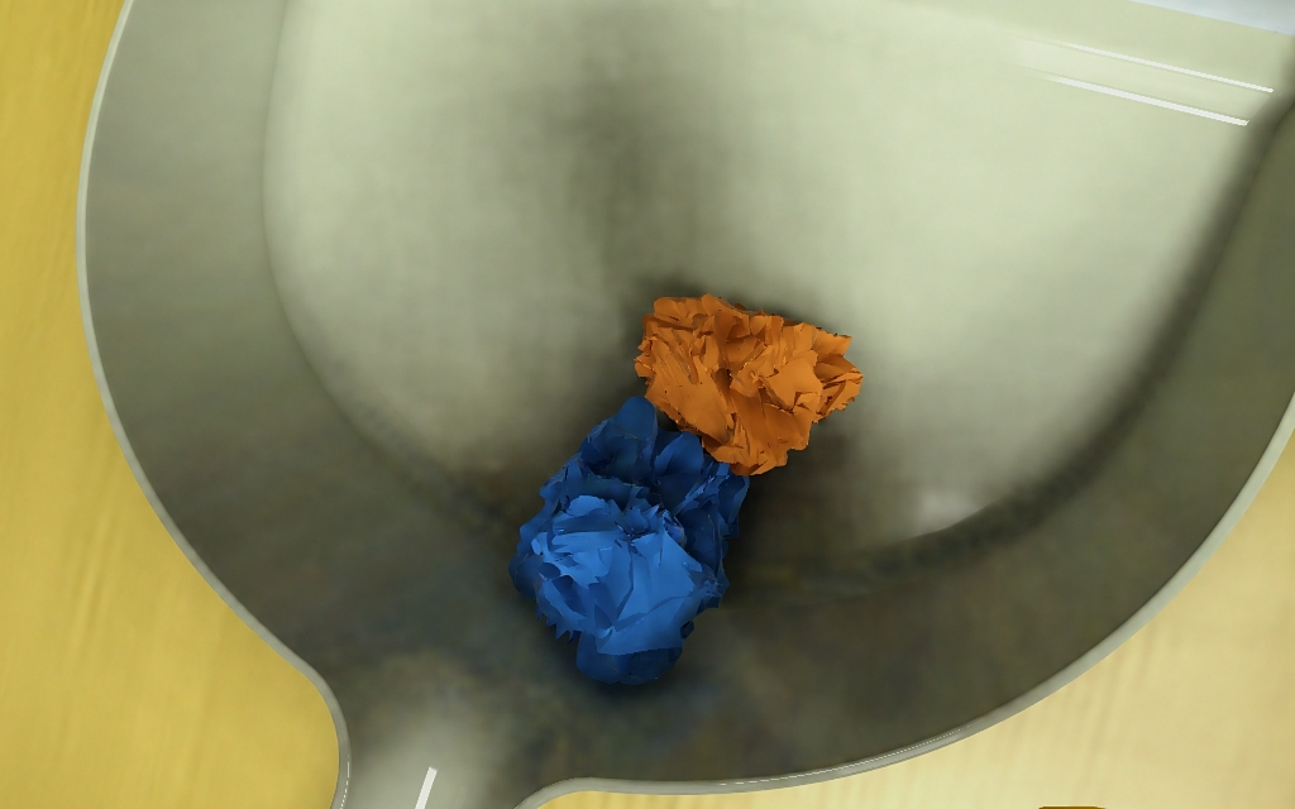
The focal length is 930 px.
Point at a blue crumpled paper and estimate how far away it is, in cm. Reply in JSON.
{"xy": [641, 539], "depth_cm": 15.3}
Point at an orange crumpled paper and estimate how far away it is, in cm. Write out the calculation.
Location: (732, 369)
Edge pixels: (635, 358), (828, 415)
Size in pixels = sqrt((828 - 635)^2 + (415 - 358)^2) = 201 px
True size: about 3.7 cm
Depth = focal length * true size / size in pixels = 930 * 3.7 / 201 = 17.1 cm
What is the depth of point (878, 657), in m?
0.158
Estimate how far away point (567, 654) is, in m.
0.170
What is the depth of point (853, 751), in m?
0.134
